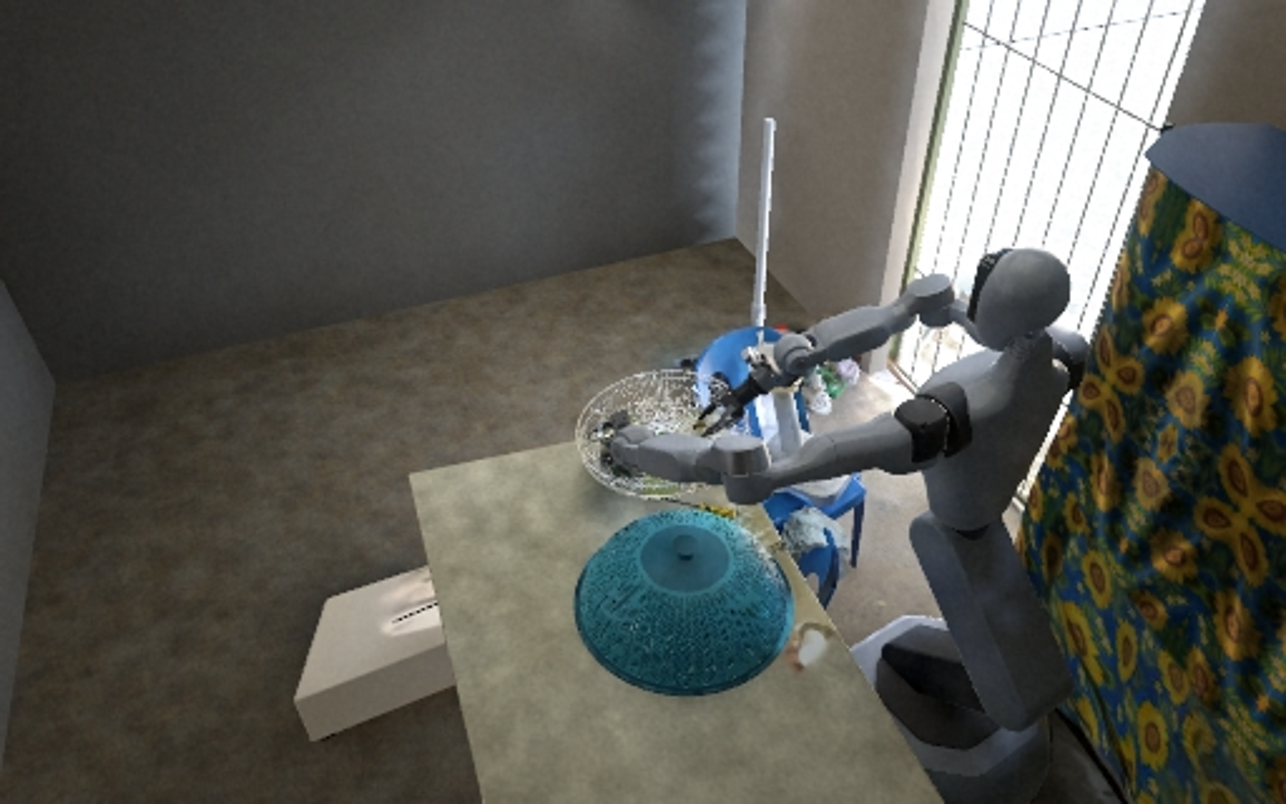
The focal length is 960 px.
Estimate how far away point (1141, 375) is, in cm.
202.8
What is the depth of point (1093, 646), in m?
2.344
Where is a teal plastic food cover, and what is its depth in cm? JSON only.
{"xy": [727, 594], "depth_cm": 192.6}
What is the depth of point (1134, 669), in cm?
222.1
